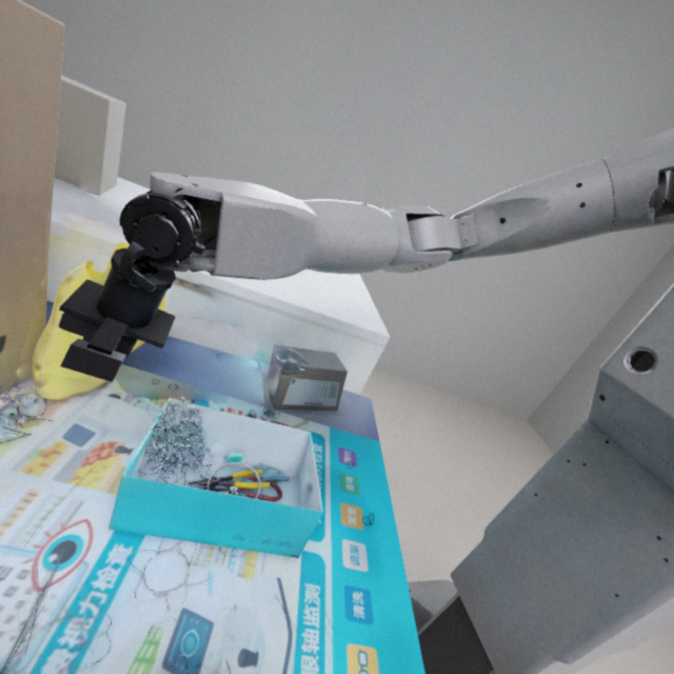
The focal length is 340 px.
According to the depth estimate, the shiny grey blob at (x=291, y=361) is 78.4 cm from the camera.
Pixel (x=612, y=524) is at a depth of 42.7 cm.
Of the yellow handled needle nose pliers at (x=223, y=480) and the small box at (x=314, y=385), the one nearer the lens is the yellow handled needle nose pliers.
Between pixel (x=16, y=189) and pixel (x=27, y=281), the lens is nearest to pixel (x=16, y=189).
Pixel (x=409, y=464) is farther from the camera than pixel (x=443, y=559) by 46.4 cm.
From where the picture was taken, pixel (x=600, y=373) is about 42.7 cm away.
